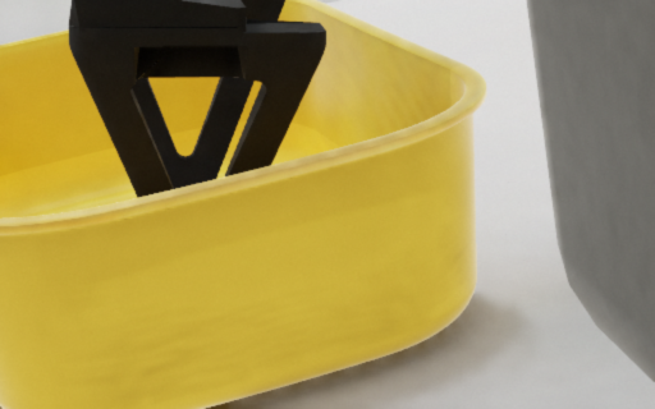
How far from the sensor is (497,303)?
487 millimetres

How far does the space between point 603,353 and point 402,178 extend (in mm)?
69

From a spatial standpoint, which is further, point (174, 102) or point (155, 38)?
point (174, 102)

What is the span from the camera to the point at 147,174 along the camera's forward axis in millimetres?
473

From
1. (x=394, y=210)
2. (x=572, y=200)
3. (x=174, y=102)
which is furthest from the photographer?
(x=174, y=102)

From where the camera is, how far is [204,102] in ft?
2.116

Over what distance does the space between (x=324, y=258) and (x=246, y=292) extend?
0.85 inches

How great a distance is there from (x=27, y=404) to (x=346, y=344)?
0.083 m

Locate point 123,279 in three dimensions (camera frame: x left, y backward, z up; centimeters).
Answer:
(5.0, -42.0, -1.8)

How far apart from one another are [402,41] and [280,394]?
0.128 metres

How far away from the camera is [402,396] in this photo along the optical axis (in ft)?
1.435

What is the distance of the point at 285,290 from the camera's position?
435mm

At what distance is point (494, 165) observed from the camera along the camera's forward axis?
609 mm

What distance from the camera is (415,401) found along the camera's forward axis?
0.433 metres

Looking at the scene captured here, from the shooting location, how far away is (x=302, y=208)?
16.87 inches

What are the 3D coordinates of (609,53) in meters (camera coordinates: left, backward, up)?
(-0.034, -0.209, 0.018)

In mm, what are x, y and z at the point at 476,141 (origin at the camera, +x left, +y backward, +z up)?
(-55, -641, 23)

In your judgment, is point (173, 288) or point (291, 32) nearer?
point (173, 288)

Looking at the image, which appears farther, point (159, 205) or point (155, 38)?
point (155, 38)

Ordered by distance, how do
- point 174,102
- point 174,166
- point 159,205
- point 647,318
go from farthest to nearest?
point 174,102
point 174,166
point 159,205
point 647,318

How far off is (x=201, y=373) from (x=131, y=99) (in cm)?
7.7

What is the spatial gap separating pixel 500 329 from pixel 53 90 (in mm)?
231

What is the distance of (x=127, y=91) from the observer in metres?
0.458
